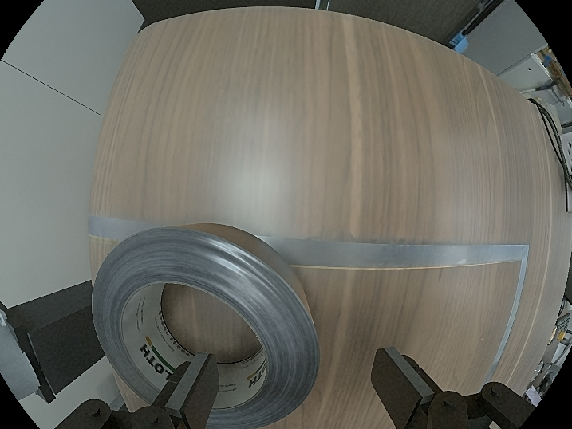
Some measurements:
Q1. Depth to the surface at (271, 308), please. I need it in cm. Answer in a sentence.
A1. The surface at (271, 308) is at a depth of 8.9 cm.

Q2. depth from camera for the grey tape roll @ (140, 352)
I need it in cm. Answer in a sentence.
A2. The picture puts the grey tape roll @ (140, 352) at a depth of 9.7 cm.

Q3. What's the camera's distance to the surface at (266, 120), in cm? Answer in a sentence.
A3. Along the camera's viewing axis, the surface at (266, 120) is 14.1 cm out.

